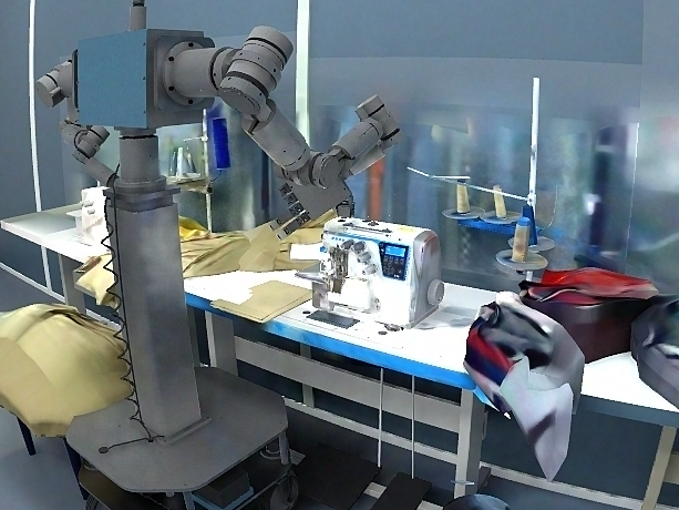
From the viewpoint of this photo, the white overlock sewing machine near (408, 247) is 1.43 m away.
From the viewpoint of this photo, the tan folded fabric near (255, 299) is 1.65 m away.
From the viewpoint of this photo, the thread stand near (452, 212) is 1.70 m away.
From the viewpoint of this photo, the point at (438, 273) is 1.53 m away.
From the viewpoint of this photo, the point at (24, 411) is 1.57 m away.
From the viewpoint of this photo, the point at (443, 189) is 1.79 m away.
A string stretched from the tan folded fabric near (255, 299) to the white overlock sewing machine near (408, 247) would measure 0.49 m.
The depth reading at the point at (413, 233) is 1.45 m.
